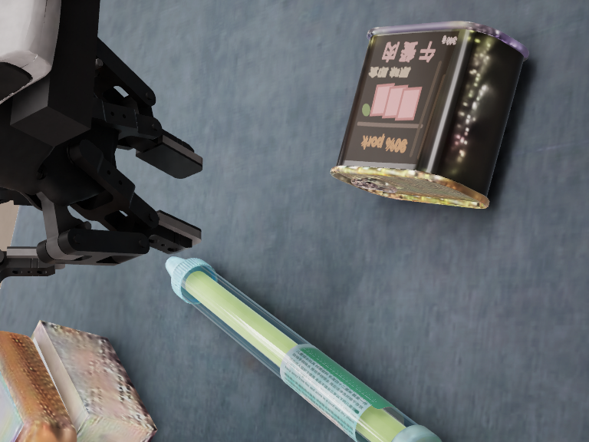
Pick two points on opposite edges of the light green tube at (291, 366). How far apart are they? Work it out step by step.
True span ≈ 2.7 cm
Edges: (282, 379), (309, 343)
Span in pixels = sqrt((309 - 282)^2 + (379 - 343)^2) = 45 px
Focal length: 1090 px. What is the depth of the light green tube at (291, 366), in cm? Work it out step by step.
Distance = focal length * true span / span in pixels = 1090 * 2.7 / 45 = 65.4 cm
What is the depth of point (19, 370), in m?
0.793
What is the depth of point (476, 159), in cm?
58.2
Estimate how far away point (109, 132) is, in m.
0.600
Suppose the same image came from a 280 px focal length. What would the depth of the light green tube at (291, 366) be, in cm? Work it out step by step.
Distance = focal length * true span / span in pixels = 280 * 2.7 / 45 = 16.8 cm
